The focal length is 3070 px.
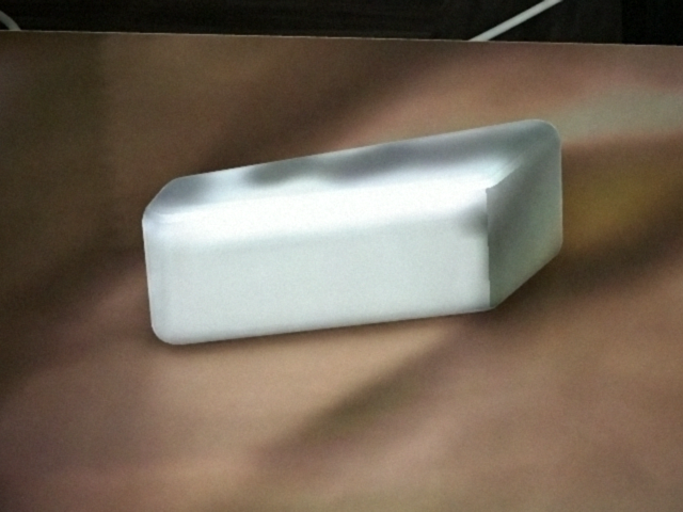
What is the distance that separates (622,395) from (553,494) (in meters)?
0.034

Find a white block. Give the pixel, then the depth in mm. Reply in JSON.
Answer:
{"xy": [381, 240], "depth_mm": 563}

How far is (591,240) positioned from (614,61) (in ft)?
0.272

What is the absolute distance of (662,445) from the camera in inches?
20.88

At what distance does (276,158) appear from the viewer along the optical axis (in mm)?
636

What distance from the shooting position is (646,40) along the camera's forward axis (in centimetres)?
142.9

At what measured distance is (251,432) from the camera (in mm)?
541

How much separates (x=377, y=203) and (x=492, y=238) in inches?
0.92

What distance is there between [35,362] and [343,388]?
59mm

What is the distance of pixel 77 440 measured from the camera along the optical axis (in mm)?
542

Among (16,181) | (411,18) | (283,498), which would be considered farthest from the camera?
(411,18)

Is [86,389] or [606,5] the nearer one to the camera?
[86,389]

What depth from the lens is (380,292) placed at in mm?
568

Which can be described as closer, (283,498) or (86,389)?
(283,498)

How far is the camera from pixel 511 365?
1.827 feet

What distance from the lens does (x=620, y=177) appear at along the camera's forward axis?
620mm

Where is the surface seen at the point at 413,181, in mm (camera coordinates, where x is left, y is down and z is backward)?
(-13, -14, -562)

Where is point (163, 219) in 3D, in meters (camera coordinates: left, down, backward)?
(0.032, -0.007, -0.555)
